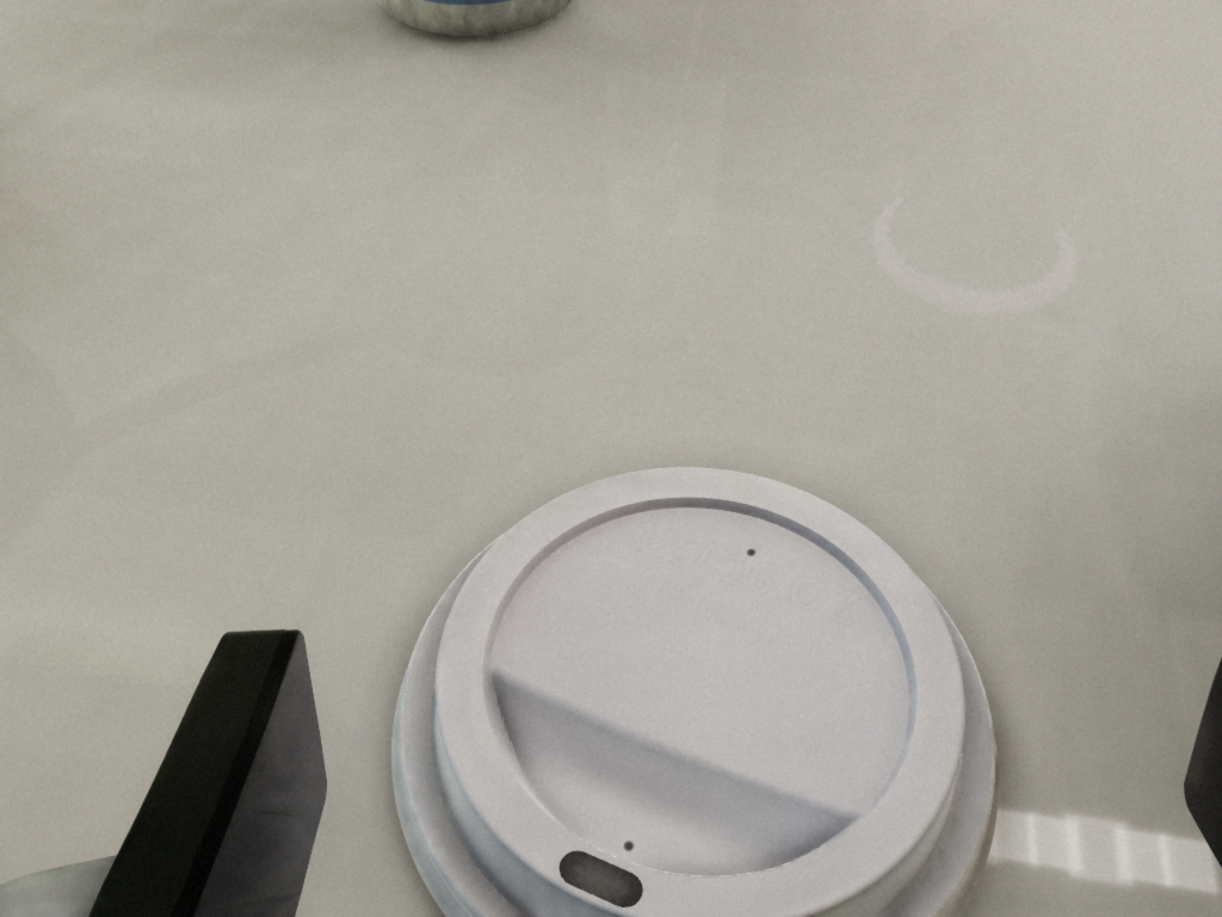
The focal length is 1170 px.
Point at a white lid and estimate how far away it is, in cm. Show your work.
Pixel: (788, 746)
Edges: (400, 691), (985, 691)
Size in the image = 985 - 400 = 585 px
Actual size ≈ 8.9 cm
Depth = focal length * actual size / size in the image = 1170 * 8.9 / 585 = 17.8 cm
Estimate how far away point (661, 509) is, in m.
0.19
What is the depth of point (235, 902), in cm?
8.8
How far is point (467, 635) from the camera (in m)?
0.17
